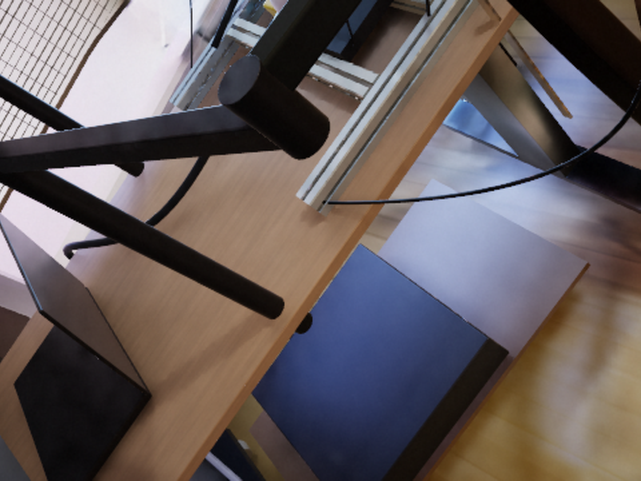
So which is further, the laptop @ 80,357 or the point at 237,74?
the laptop @ 80,357

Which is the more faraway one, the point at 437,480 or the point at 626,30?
The point at 437,480, it's more distant.

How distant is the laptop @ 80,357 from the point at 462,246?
Roughly 0.86 meters.

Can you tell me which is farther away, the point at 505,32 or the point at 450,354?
the point at 450,354

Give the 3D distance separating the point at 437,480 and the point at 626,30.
That's roughly 1.14 meters.

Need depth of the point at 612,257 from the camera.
About 1.48 meters.

